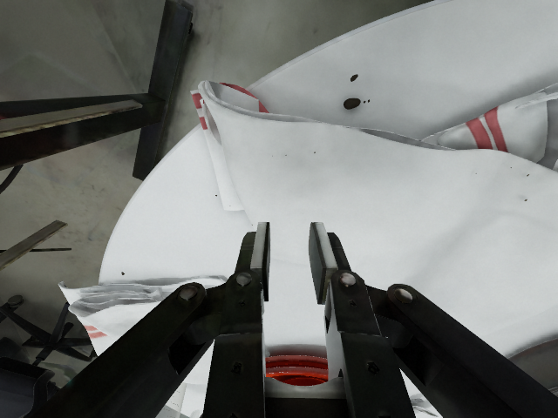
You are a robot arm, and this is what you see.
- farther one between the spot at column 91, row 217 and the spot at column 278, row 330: The spot at column 91, row 217.
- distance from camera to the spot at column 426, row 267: 18.3 cm.
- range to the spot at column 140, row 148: 82.2 cm.
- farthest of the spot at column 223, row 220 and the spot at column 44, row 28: The spot at column 44, row 28.
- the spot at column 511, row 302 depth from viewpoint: 15.2 cm.
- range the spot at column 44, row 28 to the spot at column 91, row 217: 75.7 cm.
